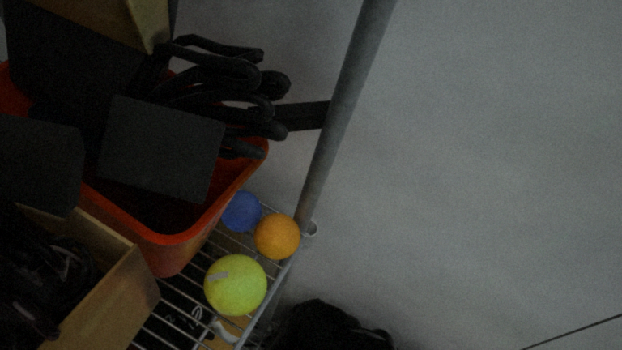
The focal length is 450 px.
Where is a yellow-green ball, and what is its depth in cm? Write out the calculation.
Position in the image: (227, 286)
Opposite edges: (203, 285), (267, 285)
Span in the image = 267 - 203 = 64 px
Actual span ≈ 8.0 cm
Depth = focal length × actual span / span in the image = 450 × 8.0 / 64 = 56.2 cm
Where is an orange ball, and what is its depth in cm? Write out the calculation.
Position in the image: (275, 234)
Opposite edges: (253, 236), (300, 236)
Span in the image = 300 - 253 = 47 px
Actual span ≈ 6.4 cm
Depth = focal length × actual span / span in the image = 450 × 6.4 / 47 = 61.3 cm
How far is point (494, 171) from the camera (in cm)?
51.3
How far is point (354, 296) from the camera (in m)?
0.940
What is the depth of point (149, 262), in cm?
52.4
